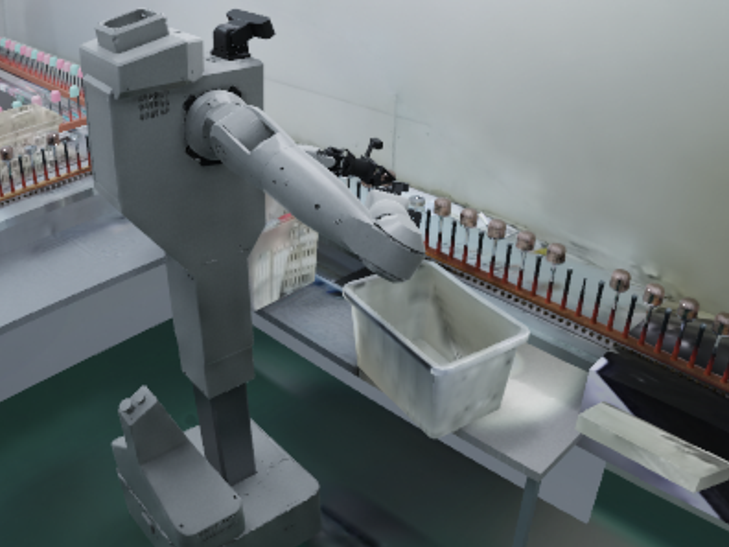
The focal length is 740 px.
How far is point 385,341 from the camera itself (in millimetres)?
1903

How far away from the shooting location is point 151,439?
6.337 feet

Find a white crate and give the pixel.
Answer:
[431, 365]

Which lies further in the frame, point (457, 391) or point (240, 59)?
point (457, 391)

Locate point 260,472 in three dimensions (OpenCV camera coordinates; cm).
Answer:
(-33.7, 62.1, 225.2)

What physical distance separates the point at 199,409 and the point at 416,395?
2.234 feet

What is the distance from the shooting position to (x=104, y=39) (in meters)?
1.464

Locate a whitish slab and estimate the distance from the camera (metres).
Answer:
(652,439), 1.624 metres

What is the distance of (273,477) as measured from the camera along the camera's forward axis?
222.9 centimetres

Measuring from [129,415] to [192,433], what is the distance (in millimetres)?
527

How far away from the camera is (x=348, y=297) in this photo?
1969 mm

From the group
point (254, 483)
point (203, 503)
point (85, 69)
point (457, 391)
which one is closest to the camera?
point (85, 69)

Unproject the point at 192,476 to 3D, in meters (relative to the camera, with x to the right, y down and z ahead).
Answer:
(-0.493, 0.561, 1.980)

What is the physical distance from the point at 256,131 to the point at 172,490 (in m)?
1.037

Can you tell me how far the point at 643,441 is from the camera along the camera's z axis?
1.620m

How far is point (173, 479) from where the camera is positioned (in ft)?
6.412

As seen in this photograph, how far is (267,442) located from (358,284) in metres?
0.698

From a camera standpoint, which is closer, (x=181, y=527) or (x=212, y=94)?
(x=212, y=94)

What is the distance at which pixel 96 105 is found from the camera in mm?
1521
